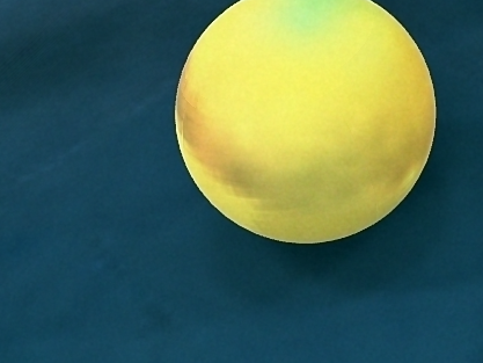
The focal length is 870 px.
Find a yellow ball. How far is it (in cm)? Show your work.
Position in the image: (328, 101)
Edge pixels: (174, 113), (435, 113)
Size in pixels = 435 - 174 = 261 px
Real size ≈ 4.8 cm
Depth = focal length * real size / size in pixels = 870 * 4.8 / 261 = 16.0 cm
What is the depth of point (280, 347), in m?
0.16
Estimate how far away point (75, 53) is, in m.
0.29
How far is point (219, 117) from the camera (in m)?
0.15
